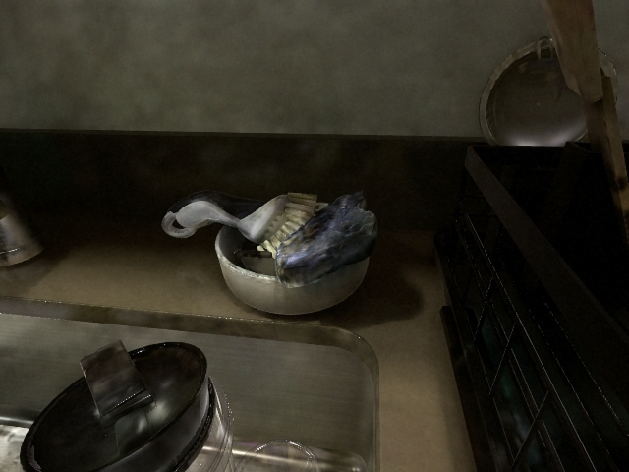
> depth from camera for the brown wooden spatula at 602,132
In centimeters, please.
Around 19.6 cm
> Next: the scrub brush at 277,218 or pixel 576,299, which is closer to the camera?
Pixel 576,299
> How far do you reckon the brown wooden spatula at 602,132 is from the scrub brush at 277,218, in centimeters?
Around 21.3 cm
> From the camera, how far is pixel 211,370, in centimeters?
Around 32.4 cm
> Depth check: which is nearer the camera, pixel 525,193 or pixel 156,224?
Pixel 525,193
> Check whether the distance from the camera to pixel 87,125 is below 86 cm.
Yes
